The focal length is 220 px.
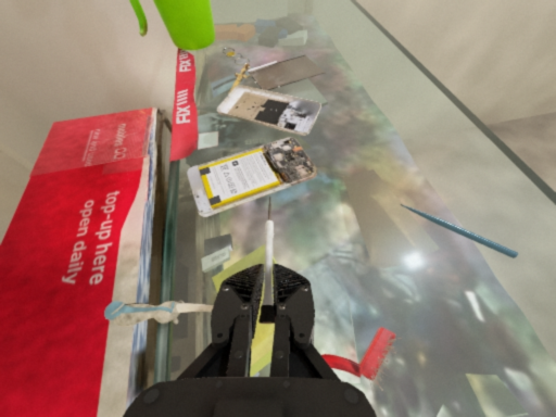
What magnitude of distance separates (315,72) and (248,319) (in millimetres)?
439

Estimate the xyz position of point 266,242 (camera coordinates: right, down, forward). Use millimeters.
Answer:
(-11, 34, 215)

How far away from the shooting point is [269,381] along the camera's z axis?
0.078 m

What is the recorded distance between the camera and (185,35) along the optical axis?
0.432m

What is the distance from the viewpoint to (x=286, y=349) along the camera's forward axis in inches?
4.20

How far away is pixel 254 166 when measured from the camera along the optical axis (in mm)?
283

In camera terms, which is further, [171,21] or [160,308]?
[171,21]

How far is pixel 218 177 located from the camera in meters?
0.274

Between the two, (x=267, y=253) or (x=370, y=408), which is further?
(x=267, y=253)

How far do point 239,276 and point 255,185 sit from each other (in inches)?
4.94

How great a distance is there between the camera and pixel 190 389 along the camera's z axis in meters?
0.075

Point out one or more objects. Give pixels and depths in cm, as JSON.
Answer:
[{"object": "toothbrush", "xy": [169, 307], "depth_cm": 19.4}, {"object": "grey phone component", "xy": [304, 110], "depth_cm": 34.5}, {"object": "red wire brush", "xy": [376, 355], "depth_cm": 17.2}, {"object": "open white phone", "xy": [240, 186], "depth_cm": 26.7}, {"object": "phone back cover", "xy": [262, 116], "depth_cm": 34.6}, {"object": "flat reflective panel", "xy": [269, 74], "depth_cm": 41.0}]

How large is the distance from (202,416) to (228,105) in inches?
14.93

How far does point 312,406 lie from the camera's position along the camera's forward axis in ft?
0.231

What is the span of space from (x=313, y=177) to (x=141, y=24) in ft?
1.506

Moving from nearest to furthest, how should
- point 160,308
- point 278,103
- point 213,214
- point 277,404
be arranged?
point 277,404
point 160,308
point 213,214
point 278,103

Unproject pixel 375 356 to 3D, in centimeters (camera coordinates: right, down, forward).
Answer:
(7.6, 11.6, 17.2)

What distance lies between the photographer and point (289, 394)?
0.242ft
